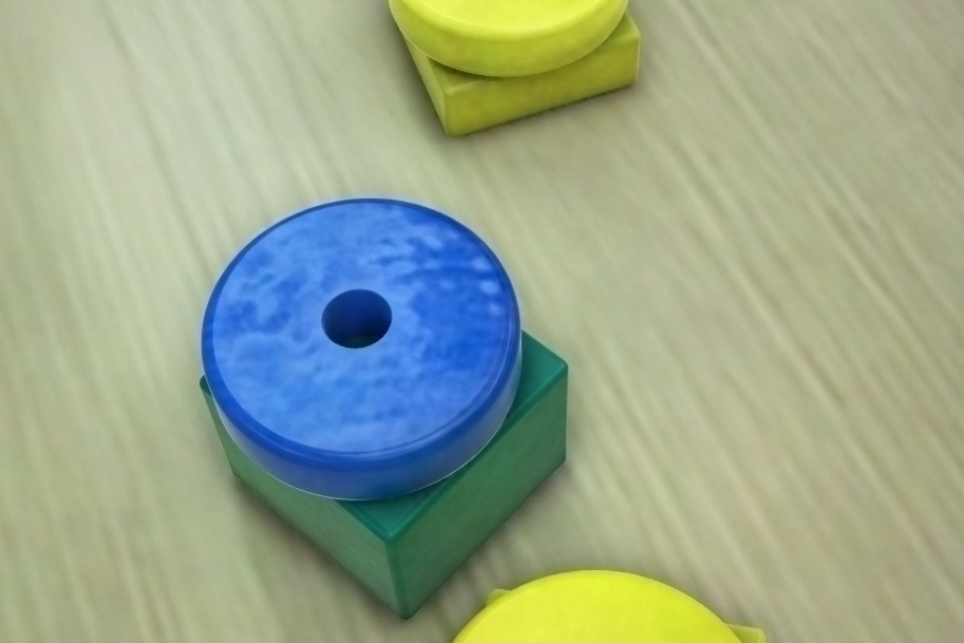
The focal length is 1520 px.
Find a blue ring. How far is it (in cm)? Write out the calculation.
Position in the image: (316, 445)
Edge pixels: (200, 348), (521, 348)
Size in the image = 521 - 200 = 321 px
Real size ≈ 3.7 cm
Depth = focal length * real size / size in the image = 1520 * 3.7 / 321 = 17.5 cm
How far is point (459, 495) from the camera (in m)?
0.18
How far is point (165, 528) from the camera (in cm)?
20.4
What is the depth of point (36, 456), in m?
0.21
